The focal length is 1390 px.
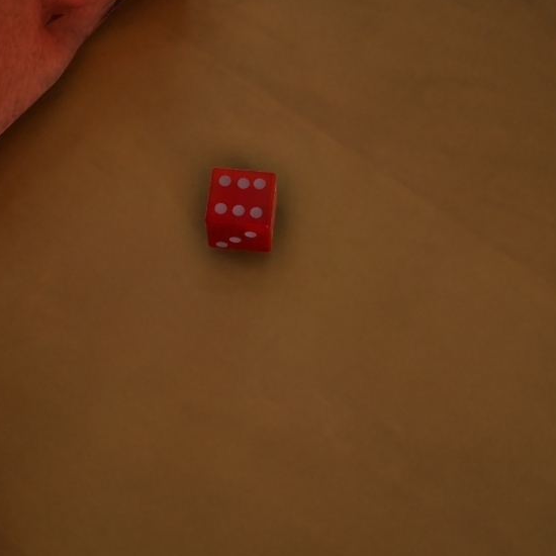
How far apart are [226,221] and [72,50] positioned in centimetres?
6.7

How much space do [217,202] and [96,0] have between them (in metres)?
0.066

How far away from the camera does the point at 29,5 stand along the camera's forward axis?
0.316m

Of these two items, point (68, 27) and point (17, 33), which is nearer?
point (17, 33)

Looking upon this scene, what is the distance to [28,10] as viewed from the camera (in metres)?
0.316

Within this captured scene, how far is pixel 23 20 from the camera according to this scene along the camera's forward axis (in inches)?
12.39

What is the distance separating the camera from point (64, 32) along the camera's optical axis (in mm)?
345

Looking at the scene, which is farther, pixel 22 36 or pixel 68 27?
pixel 68 27

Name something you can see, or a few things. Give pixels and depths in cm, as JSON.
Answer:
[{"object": "red die", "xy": [233, 211], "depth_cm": 31.5}]

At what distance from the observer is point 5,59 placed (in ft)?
1.031

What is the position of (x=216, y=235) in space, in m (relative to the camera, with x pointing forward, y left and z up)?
(0.319, 0.014, 0.010)

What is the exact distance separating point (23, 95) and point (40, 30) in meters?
0.016

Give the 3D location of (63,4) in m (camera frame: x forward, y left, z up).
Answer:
(0.339, 0.052, 0.067)

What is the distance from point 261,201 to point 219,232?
0.039 ft

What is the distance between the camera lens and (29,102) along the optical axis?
1.089 ft

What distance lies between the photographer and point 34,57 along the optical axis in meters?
0.325

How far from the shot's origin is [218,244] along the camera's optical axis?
324 mm
